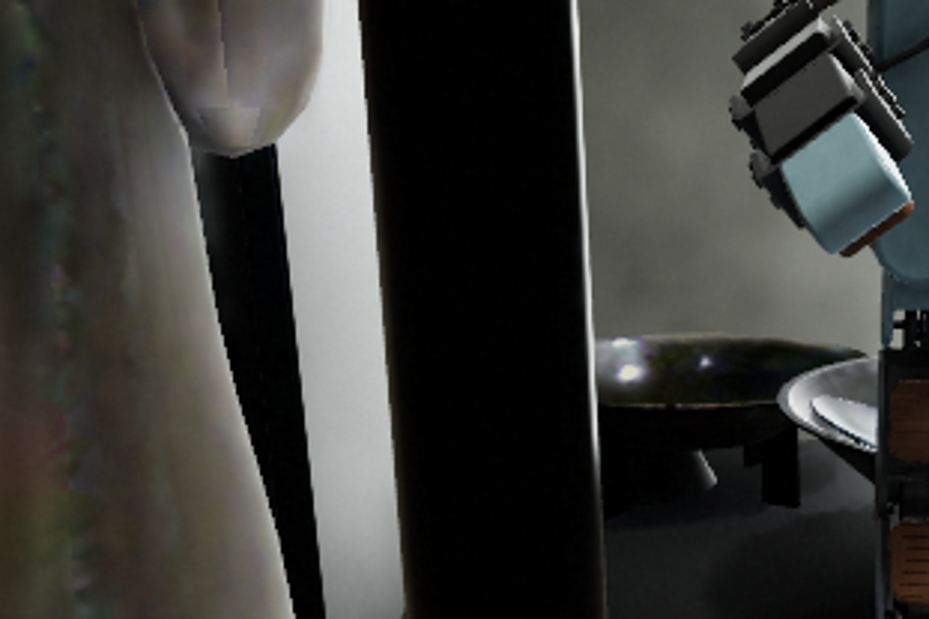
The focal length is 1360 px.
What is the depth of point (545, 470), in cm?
15.6
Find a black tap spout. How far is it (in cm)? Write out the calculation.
Location: (440, 156)
Opposite edges: (382, 339), (594, 328)
Size in the image = √((594 − 382)² + (339 − 328)²) = 212 px
Actual size ≈ 2.5 cm
Distance = focal length × actual size / size in the image = 1360 × 2.5 / 212 = 16.0 cm
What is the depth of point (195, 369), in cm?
19.3
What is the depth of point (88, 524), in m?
0.19
